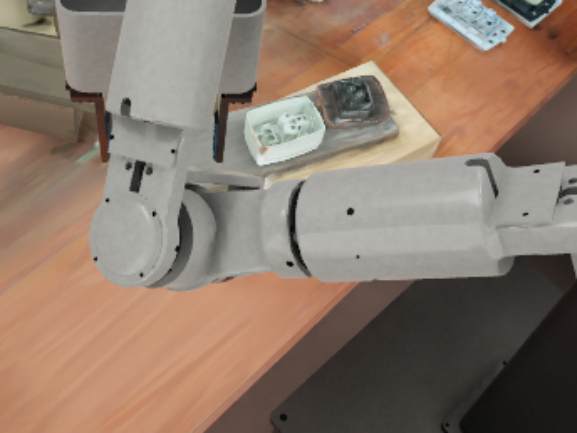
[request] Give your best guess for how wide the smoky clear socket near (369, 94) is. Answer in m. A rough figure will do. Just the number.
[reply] 0.09
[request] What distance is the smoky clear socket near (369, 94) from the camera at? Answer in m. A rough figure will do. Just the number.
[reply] 1.08
